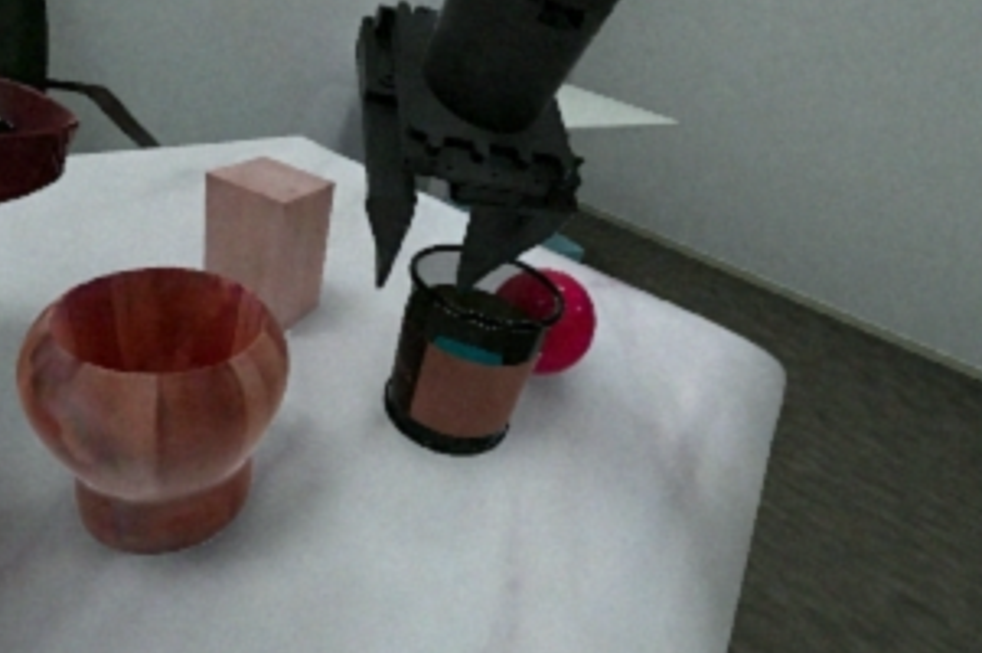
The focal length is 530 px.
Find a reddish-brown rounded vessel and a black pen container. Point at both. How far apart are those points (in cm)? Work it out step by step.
Reddish-brown rounded vessel: at (125, 419), depth ≈ 17.2 cm
Black pen container: at (429, 393), depth ≈ 29.5 cm
Difference across the image ≈ 10.0 cm
Depth difference = 29.5 - 17.2 = 12.3 cm
Distance = √(difference across the image² + depth difference²) = √(10.0² + 12.3²) = 15.9 cm
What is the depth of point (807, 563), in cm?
128.3
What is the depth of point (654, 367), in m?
0.457
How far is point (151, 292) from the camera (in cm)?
23.4
